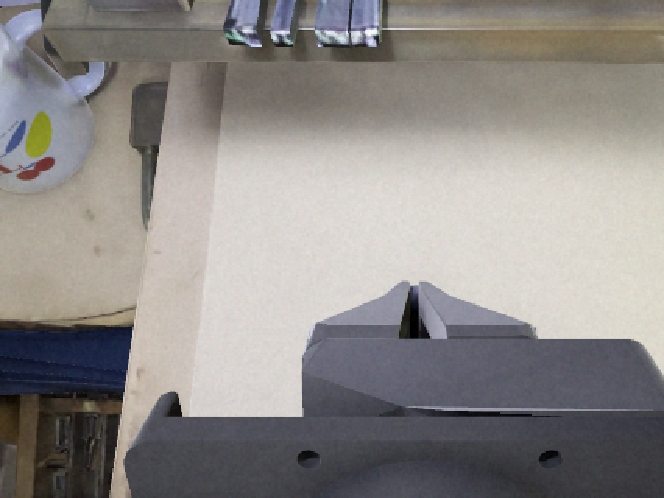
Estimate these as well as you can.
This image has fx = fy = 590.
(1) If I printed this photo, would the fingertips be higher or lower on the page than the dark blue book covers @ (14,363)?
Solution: higher
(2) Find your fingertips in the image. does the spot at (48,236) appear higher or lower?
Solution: higher
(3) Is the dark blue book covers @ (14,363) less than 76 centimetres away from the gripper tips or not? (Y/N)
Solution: Y
